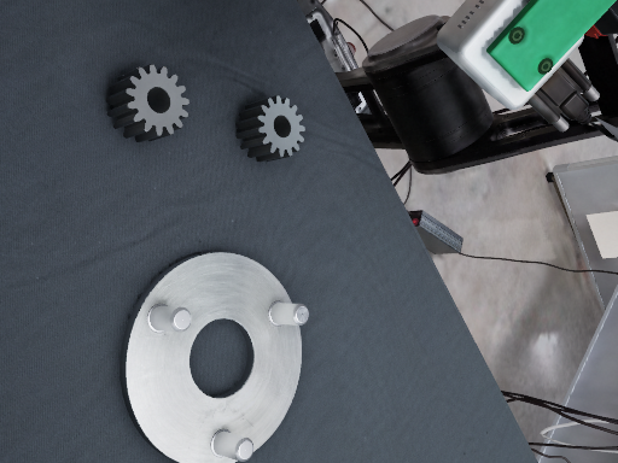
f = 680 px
point (149,355) observed depth = 40.4cm
camera distance point (291,69) minus point (6,271) = 14.7cm
the silver carrier plate at (156,417) depth from viewpoint = 40.5cm
lens-to-gear at (278,140) distance = 45.9cm
point (289,62) camera range = 50.5cm
point (145,72) depth (from camera) = 39.3cm
point (185,177) or point (17,324) farther away = point (185,177)
